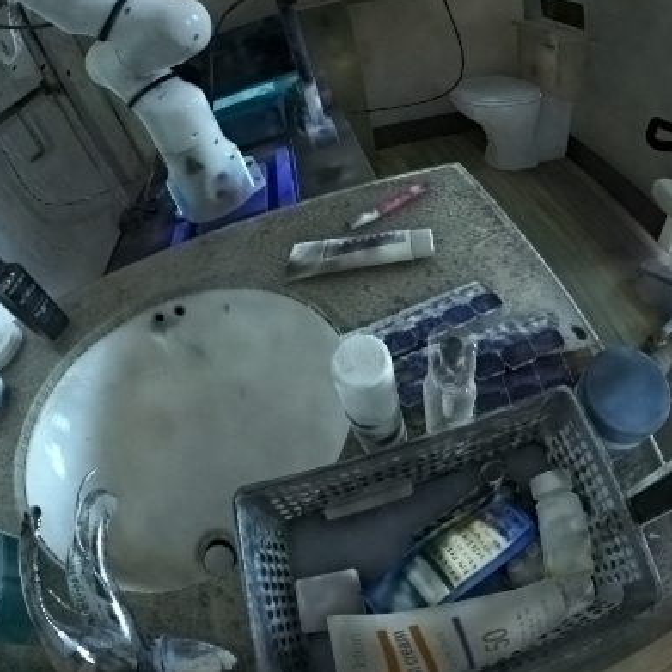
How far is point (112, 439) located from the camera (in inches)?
18.99

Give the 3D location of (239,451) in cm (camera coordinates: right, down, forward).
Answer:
(-11.9, 14.3, 46.9)

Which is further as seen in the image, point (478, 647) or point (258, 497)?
point (258, 497)

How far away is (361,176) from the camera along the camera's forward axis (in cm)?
74.0

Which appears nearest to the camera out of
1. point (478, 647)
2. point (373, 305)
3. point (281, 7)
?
point (478, 647)

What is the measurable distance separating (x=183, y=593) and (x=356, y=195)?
1.596 feet

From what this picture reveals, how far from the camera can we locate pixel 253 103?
96.5 cm

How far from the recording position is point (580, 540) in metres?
0.184

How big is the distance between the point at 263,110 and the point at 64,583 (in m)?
1.063

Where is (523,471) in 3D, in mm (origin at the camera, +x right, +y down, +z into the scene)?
(138, 98, 258)

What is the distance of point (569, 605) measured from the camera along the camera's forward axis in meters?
0.161

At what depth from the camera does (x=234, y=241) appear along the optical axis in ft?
1.635

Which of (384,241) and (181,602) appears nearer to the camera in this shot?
(181,602)

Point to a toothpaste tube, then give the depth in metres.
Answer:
[377, 246], 0.401 metres

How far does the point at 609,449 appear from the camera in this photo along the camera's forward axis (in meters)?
0.224

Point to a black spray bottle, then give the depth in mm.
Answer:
[26, 305], 408 mm

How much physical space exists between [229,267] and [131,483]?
31.8 cm

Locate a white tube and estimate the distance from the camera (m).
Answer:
(385, 647), 0.165 m

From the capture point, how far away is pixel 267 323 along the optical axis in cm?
48.0

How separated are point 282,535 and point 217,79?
3.619 feet
